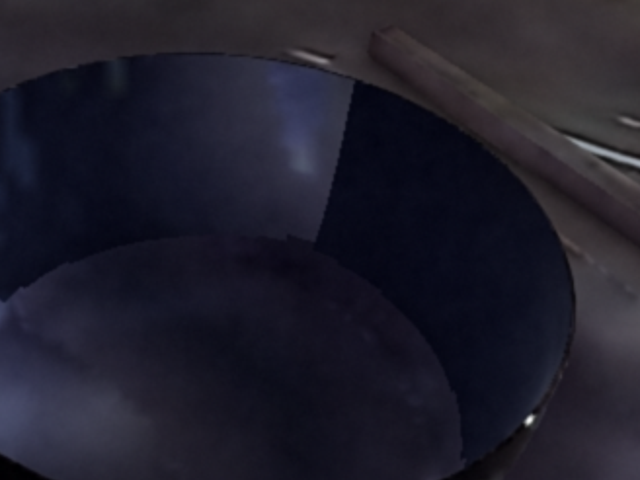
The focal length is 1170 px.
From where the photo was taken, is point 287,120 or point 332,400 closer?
point 332,400

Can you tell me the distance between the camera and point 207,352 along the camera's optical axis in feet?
1.507

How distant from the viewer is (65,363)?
0.445 m

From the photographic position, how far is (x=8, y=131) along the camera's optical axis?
1.451 ft

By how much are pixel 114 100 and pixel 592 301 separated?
224 millimetres

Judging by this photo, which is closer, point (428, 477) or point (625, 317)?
point (428, 477)

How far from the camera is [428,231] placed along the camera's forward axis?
1.563 ft

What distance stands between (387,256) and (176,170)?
0.315ft

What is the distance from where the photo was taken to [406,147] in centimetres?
47.2

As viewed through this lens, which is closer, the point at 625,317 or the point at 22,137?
the point at 22,137

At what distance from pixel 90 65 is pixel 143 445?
14.9 centimetres

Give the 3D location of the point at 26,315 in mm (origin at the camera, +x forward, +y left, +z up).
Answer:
(460, 117, -30)

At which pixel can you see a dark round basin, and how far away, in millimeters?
[110,305], 472 millimeters

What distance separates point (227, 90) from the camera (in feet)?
1.577

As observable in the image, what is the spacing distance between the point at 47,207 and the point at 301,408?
132mm

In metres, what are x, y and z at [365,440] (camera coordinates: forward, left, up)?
(0.435, -0.017, -0.075)

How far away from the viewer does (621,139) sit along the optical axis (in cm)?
62.1

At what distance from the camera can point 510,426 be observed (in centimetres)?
40.3
